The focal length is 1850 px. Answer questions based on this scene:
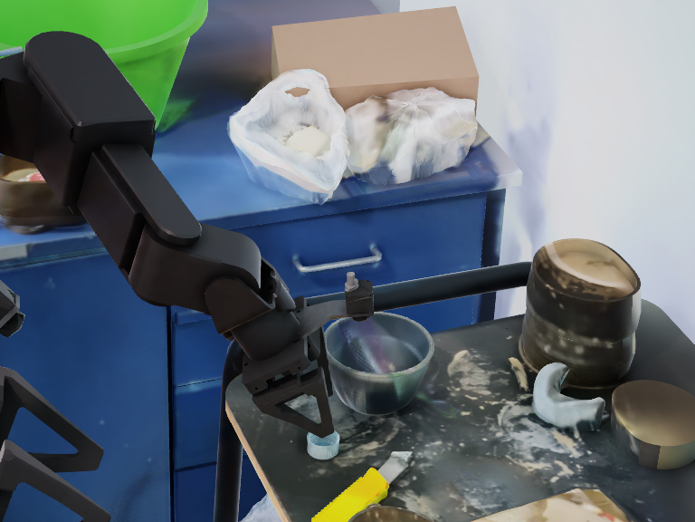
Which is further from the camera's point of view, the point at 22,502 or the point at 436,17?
the point at 436,17

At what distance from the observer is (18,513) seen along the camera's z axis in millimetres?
2292

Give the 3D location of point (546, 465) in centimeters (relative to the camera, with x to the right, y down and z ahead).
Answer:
(19.0, 19.6, 177.4)

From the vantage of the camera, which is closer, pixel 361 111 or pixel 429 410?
pixel 429 410

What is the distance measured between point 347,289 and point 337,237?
1.881 feet

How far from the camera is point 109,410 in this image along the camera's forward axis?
2261mm

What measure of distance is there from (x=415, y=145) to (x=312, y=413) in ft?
1.643

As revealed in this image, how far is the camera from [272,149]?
7.100 ft

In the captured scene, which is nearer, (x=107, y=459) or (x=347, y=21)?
(x=107, y=459)

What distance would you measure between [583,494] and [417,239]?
618mm

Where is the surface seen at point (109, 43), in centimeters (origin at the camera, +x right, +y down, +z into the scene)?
(-31.1, -28.3, 241.6)

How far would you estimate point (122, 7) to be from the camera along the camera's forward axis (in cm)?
240.0

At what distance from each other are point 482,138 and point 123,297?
506 mm

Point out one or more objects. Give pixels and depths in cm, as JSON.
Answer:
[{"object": "short brown cylinder", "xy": [642, 423], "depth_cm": 178.6}, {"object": "dark brown round container", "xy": [594, 341], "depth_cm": 185.6}, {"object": "white plastic bag", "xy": [261, 143], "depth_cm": 216.7}]

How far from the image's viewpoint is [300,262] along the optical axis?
2.242 meters

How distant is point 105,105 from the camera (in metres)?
1.725

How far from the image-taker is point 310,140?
7.316 feet

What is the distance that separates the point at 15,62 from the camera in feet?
5.878
